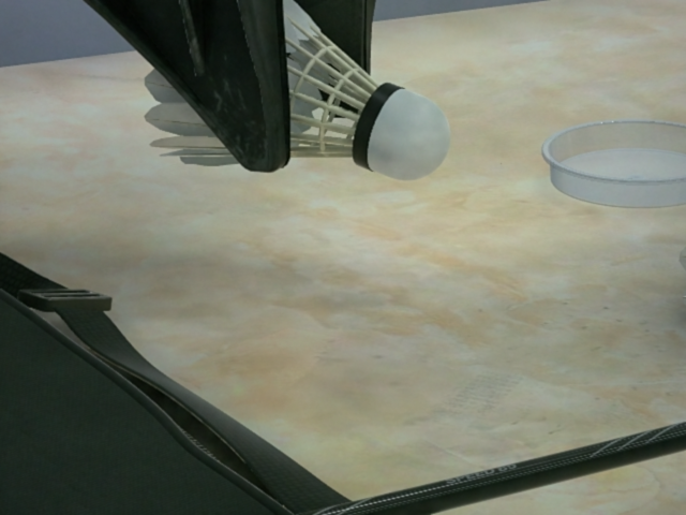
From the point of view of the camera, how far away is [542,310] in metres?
0.730

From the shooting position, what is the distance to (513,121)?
2.954 feet

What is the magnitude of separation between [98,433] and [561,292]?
0.657 ft

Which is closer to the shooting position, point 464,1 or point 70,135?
point 70,135

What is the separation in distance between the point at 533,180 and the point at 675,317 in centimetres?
12.9

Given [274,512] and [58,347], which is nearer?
[274,512]

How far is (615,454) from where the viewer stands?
0.568 m

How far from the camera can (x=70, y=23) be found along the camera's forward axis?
3.480 feet

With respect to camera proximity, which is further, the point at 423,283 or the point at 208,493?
the point at 423,283

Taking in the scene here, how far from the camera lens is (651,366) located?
2.263 ft

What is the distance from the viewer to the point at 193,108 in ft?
2.350

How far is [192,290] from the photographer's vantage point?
29.57 inches

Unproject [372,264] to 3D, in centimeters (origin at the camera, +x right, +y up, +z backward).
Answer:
(0.9, -0.2, -76.8)

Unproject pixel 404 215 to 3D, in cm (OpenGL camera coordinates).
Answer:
(2.1, 1.4, -81.0)

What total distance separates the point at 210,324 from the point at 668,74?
11.68 inches

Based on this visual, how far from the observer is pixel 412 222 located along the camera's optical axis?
0.803m

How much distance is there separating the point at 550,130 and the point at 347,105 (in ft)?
0.489
